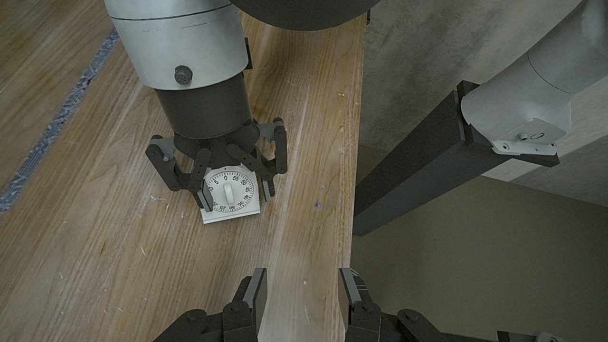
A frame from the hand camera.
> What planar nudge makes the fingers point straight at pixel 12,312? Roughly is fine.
left: 13 inches; down: 4 inches
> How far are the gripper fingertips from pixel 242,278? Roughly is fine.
9 inches
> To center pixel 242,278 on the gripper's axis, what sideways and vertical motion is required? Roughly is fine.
left: 3 inches; down: 4 inches
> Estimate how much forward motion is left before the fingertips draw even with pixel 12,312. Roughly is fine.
5 inches
